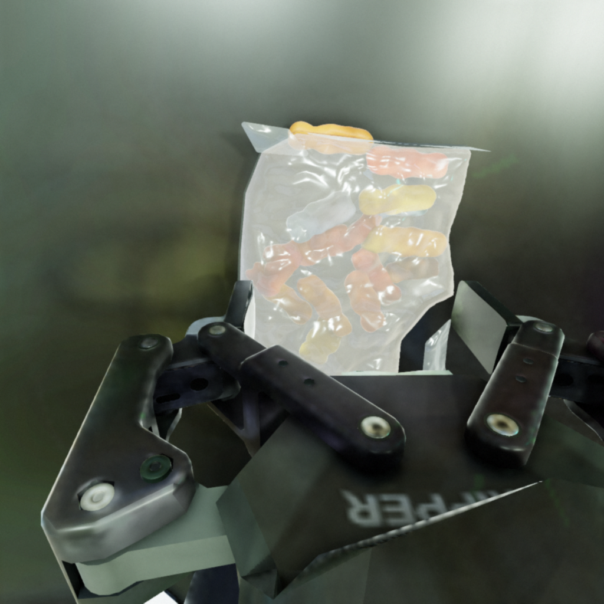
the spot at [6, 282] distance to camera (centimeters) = 17
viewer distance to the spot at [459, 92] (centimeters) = 15
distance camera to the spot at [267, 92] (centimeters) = 14
